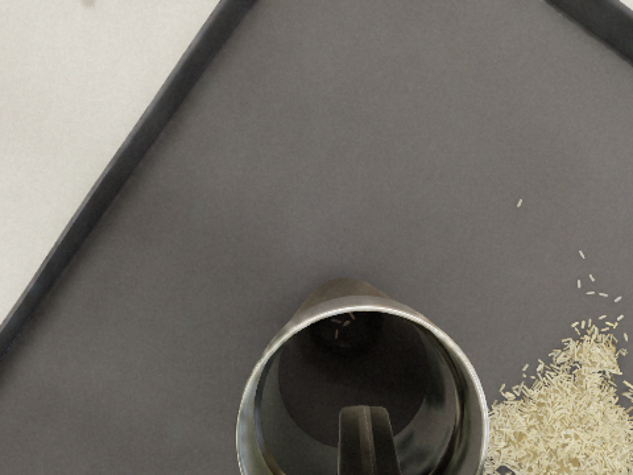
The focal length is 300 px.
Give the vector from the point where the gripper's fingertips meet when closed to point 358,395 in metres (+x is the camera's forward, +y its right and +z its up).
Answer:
(0.083, 0.011, -0.029)

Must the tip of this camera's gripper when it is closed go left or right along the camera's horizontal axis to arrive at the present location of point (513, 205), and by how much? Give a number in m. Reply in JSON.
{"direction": "right", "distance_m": 0.142}

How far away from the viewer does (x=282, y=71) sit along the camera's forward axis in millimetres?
233

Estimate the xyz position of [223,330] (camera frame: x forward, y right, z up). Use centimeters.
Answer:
(23.3, -6.6, -6.9)

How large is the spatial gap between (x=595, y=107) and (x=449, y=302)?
194 millimetres

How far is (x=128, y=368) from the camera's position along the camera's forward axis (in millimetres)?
237

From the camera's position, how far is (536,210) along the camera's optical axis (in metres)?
0.22

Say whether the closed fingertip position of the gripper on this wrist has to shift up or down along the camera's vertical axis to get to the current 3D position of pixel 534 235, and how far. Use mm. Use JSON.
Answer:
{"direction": "up", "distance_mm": 58}

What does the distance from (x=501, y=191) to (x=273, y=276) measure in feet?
0.61

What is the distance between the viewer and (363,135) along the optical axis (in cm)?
22.9

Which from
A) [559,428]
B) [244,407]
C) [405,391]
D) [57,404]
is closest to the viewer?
[244,407]

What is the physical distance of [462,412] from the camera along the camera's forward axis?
0.316ft

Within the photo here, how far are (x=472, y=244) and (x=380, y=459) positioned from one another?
20.0cm

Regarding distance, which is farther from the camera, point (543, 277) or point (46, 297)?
point (46, 297)

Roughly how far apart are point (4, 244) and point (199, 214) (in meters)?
0.14

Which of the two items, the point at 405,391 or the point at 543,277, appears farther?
the point at 543,277

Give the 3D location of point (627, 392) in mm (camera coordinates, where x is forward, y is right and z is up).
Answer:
(212, 242, -120)

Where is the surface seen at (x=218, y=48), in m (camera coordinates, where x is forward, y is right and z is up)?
(0.233, -0.070, 0.140)

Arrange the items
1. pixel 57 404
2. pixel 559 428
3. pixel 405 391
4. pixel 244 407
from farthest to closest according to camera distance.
1. pixel 57 404
2. pixel 559 428
3. pixel 405 391
4. pixel 244 407

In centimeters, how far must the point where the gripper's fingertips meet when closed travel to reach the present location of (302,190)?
17.8

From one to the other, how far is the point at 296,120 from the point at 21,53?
0.21 m

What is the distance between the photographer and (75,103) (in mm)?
246

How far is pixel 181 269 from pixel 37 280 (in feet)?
0.28

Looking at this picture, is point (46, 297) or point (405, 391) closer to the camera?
point (405, 391)

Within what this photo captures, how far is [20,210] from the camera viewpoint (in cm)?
24.7

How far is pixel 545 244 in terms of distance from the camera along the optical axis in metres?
0.22

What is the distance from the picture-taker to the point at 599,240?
0.22 metres
